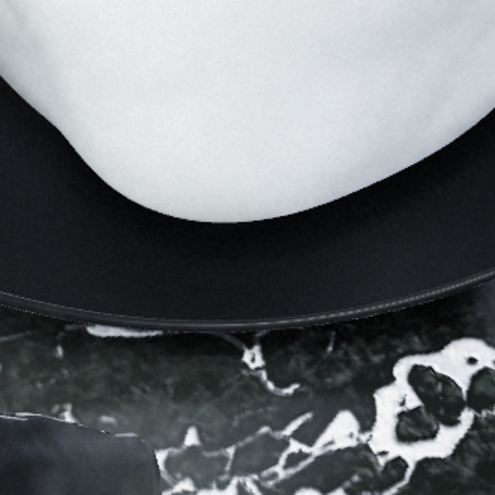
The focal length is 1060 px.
Question: lateral delta fingertips to the surface at column 287, row 333
Report lengths in centimetres.
Answer: left: 1.4

Question: Along the gripper's pointing direction, how far is the fingertip plane from the surface at column 287, row 333 (centimetres)?
Answer: 12.2

